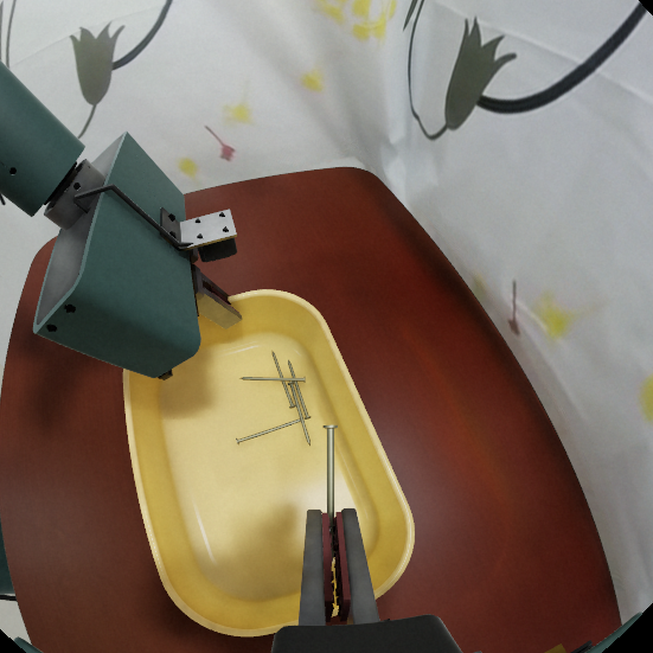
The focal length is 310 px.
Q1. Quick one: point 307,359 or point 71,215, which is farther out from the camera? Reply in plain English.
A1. Point 307,359 is the more distant one.

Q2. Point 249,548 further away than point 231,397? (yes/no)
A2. No.

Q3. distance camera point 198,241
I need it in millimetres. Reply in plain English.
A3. It's about 166 millimetres away.

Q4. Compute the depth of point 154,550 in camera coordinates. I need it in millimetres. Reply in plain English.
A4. I'd say 135 millimetres.

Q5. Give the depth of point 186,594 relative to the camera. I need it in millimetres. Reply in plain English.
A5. Estimated at 131 millimetres.

